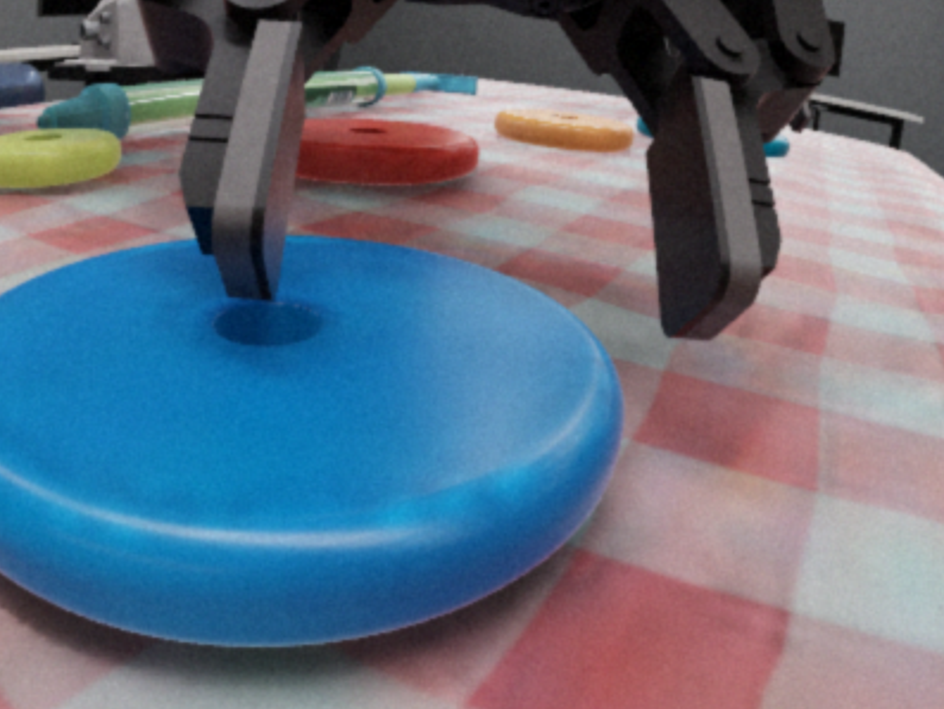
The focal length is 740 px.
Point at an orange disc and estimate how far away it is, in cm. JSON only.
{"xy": [581, 134], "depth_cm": 40.5}
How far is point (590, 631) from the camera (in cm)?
7.6
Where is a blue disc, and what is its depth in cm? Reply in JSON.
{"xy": [139, 455], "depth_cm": 7.3}
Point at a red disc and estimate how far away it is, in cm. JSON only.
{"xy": [331, 141], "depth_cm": 28.2}
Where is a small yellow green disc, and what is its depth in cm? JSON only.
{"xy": [36, 151], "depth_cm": 24.7}
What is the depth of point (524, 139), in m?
0.42
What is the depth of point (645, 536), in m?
0.09
